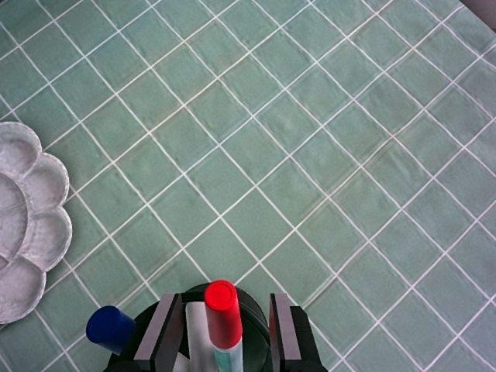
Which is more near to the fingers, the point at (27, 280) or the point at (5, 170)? the point at (27, 280)
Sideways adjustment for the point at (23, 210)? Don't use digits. left: one hundred seventy-five millimetres
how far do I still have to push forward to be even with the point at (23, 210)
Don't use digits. one hundred thirty-seven millimetres
